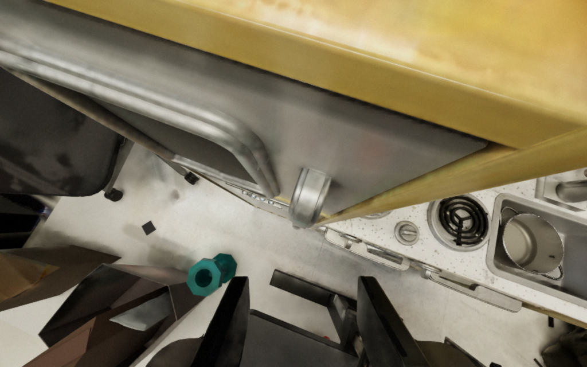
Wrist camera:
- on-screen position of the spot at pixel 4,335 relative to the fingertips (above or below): below
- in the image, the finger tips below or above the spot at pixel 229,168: below
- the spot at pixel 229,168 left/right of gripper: left
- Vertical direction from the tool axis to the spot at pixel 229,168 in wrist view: up
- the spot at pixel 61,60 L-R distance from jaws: left by 0.107 m
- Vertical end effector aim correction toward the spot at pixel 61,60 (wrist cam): up
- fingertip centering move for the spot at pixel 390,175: right by 0.036 m and up by 0.051 m
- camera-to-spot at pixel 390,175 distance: 0.085 m
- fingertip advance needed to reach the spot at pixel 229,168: 0.135 m
